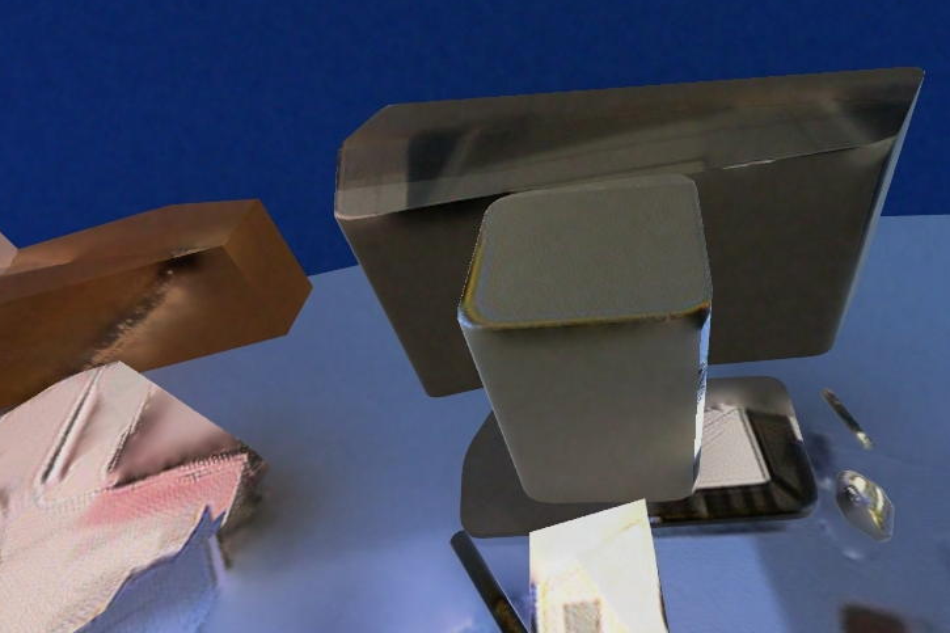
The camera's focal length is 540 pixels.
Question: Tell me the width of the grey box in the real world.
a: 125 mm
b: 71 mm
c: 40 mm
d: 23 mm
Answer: a

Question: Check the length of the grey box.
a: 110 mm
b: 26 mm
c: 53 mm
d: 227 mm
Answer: d

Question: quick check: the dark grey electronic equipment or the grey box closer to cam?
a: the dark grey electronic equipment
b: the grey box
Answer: b

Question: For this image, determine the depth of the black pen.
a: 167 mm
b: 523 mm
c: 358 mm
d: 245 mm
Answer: c

